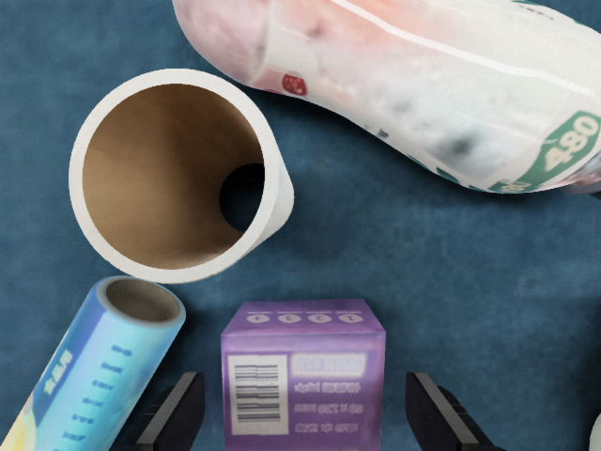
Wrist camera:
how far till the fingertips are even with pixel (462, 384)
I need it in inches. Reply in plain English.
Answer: The axial distance from the jaws to pixel (462, 384) is 1.5 in.
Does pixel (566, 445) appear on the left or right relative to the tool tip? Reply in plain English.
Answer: To bring the tool in line with pixel (566, 445), nudge it right.
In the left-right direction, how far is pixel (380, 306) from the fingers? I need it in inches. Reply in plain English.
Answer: Relative to the jaws, the side-to-side position of pixel (380, 306) is 1.8 in to the right.
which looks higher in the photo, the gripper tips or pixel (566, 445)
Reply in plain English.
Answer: The gripper tips are higher in the photo.
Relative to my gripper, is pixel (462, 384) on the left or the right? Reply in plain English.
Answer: Pixel (462, 384) lies to the gripper's right.
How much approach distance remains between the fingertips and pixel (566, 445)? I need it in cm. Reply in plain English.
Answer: Pixel (566, 445) lies ahead of the gripper tips, along the gripper axis, by 3.6 cm.
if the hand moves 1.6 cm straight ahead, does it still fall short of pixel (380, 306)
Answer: yes
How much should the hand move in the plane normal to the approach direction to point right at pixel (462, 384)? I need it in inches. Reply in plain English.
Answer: The alignment correction needed for pixel (462, 384) in the gripper's own frame is 3.7 in to the right and 1.0 in down.
